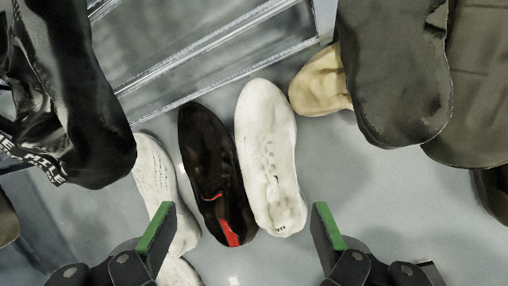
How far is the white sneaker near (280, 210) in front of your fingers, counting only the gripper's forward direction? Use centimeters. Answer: That'd be 14.9 centimeters.
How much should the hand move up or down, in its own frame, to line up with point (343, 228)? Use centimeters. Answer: The TCP, moving up or down in the end effector's frame to center on point (343, 228), needs to go 17.5 centimeters down.
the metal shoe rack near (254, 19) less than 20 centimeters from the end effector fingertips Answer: Yes.
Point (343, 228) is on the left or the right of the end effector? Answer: I'm going with right.
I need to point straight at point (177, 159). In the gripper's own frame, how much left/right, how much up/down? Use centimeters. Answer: Move the gripper 14.3 centimeters to the left and 9.9 centimeters down.
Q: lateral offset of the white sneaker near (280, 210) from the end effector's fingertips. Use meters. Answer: Looks like 0.050 meters to the right.
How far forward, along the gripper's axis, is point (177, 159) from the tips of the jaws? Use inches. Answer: 10.7 inches more.
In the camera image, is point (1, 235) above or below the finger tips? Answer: Point (1, 235) appears below the finger tips in the camera image.
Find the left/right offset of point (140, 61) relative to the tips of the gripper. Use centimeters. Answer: Something like 20.2 centimeters to the left.
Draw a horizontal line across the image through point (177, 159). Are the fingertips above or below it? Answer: The fingertips appear below point (177, 159) in the image.
